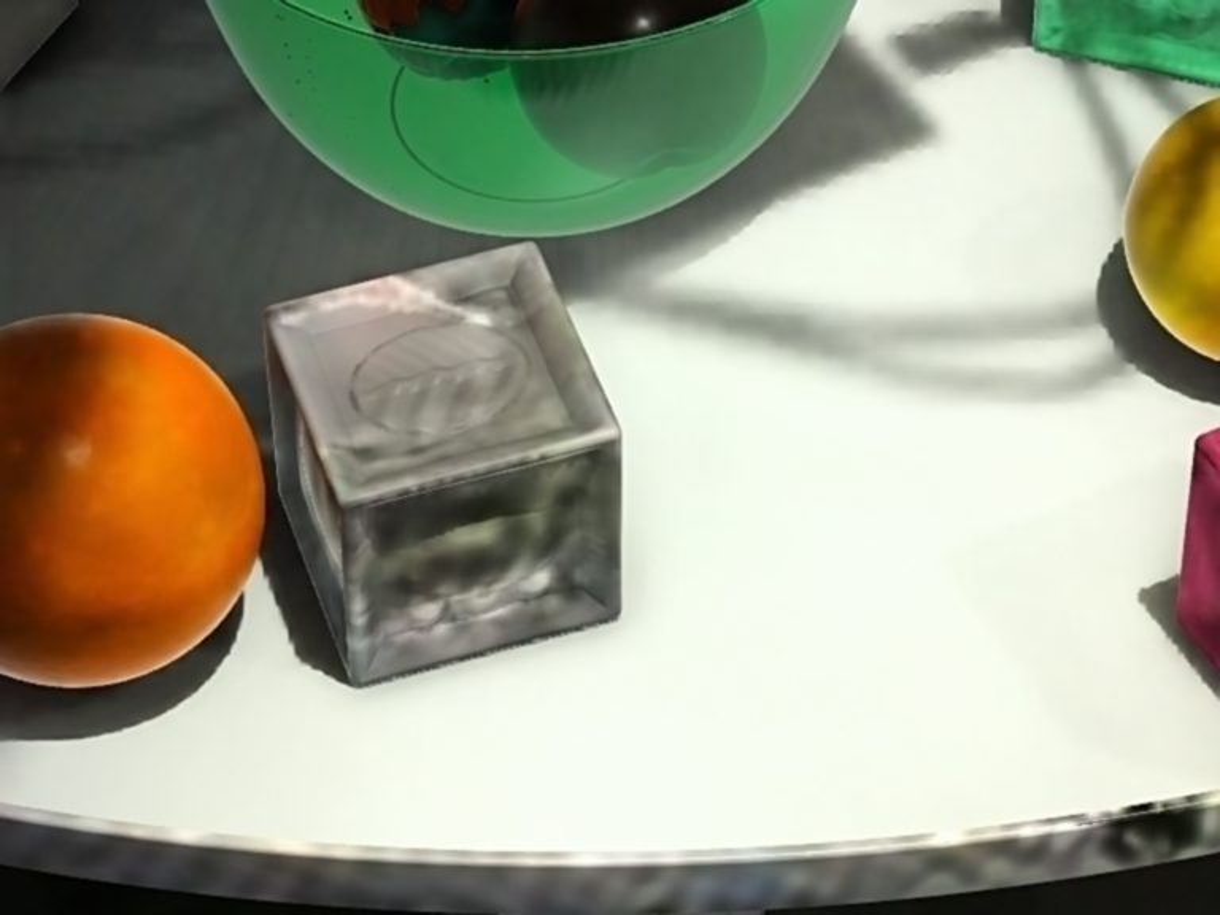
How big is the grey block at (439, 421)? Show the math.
Physical size ≈ 7.4 cm
Edge pixels: (400, 273), (499, 647)
Size in pixels = sqrt((499 - 400)^2 + (647 - 273)^2) = 387 px
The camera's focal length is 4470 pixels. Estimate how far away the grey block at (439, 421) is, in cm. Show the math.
Distance from the camera = focal length * physical size / size in pixels = 4470 * 7.4 / 387 = 85.5 cm
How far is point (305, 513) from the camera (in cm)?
87.2
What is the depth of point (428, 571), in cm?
83.6
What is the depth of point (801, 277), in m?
0.924
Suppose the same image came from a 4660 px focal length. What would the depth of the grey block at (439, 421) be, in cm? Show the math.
Distance from the camera = focal length * physical size / size in pixels = 4660 * 7.4 / 387 = 89.1 cm
